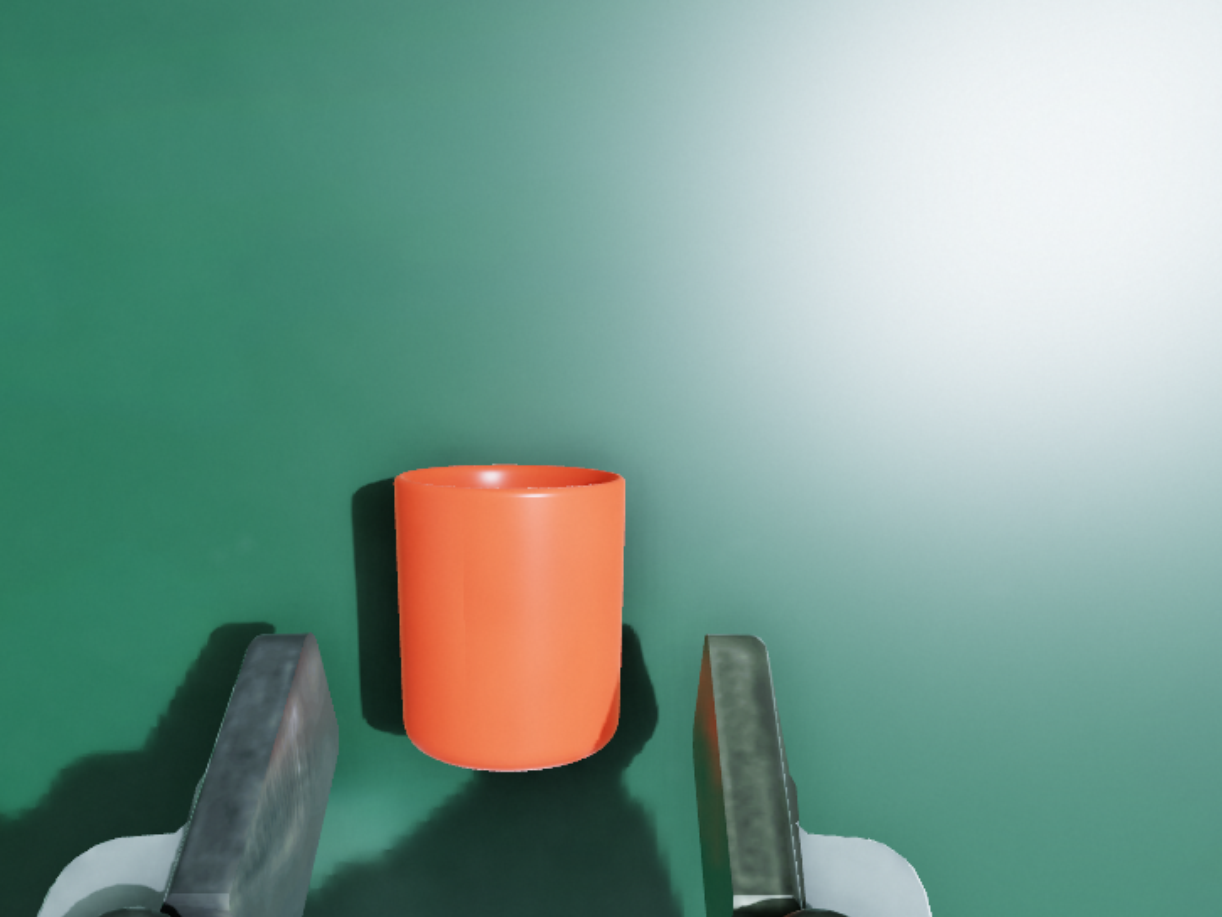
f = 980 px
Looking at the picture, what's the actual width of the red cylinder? approx. 2.8 centimeters
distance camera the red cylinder approx. 11.7 centimeters
